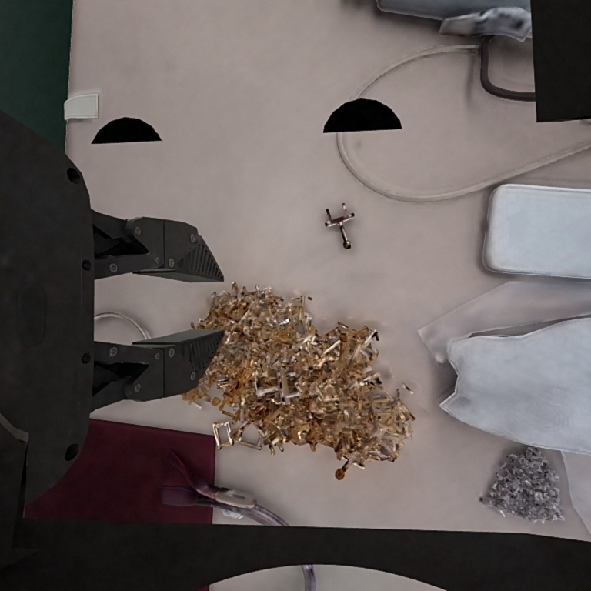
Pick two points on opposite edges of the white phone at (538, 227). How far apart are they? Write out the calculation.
Real span ≈ 7.2 cm
Edges: (535, 274), (541, 186)
Span in the image = sqrt((541 - 535)^2 + (274 - 186)^2) = 88 px
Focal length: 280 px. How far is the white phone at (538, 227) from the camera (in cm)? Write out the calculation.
Distance from the camera = focal length * real span / span in the image = 280 * 7.2 / 88 = 22.9 cm
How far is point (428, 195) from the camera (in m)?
0.24
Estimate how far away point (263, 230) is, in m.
0.26
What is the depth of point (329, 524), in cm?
24.5
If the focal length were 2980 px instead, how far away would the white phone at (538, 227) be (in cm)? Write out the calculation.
Distance from the camera = focal length * real span / span in the image = 2980 * 7.2 / 88 = 243.8 cm
